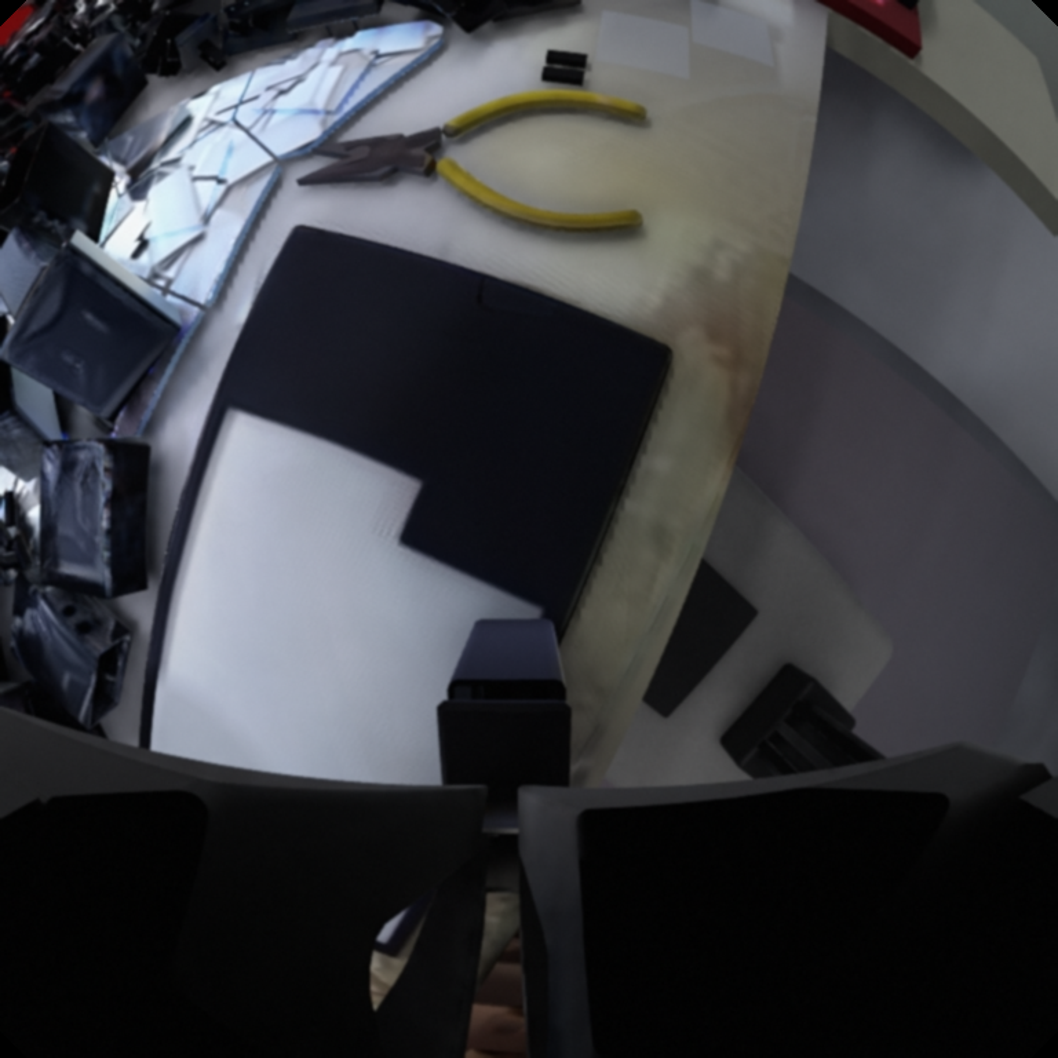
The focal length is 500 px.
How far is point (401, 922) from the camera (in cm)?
15.0
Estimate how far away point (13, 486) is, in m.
0.14
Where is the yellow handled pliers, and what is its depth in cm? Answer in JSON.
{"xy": [361, 160], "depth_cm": 13.4}
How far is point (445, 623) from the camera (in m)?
0.14
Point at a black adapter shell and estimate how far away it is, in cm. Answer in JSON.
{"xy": [514, 660], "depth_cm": 10.4}
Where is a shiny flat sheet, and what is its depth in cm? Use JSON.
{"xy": [255, 117], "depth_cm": 13.2}
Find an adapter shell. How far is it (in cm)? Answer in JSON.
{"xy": [95, 343], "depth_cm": 10.7}
